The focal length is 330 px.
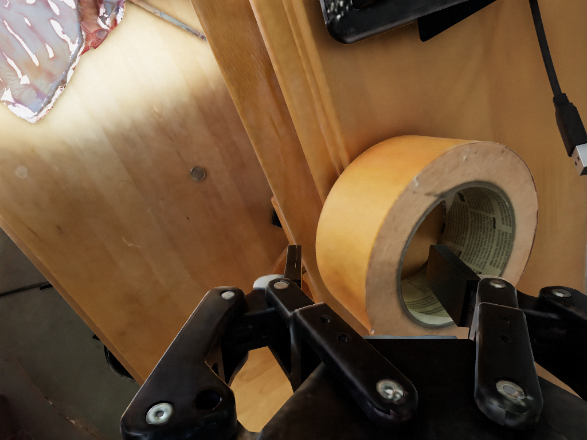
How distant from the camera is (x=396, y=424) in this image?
67mm

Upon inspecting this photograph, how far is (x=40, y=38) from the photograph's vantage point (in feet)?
1.375

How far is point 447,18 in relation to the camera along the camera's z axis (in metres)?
0.160

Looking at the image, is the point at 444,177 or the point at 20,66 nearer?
the point at 444,177

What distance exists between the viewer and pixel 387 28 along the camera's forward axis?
0.152 meters

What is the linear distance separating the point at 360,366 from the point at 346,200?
0.333ft

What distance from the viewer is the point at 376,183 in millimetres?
156

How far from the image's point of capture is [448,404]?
7.5 centimetres

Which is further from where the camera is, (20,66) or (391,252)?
(20,66)

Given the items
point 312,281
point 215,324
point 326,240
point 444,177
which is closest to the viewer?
point 215,324

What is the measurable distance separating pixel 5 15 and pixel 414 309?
1.817 ft

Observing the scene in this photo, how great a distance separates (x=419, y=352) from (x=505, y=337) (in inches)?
0.87

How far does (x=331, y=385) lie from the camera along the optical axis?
8.1 centimetres

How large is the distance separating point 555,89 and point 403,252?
0.132 m

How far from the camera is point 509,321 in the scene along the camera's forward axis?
0.093 m

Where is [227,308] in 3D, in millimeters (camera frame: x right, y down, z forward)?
(-21, 28, 107)

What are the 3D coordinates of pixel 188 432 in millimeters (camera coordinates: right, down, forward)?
(-21, 43, 68)
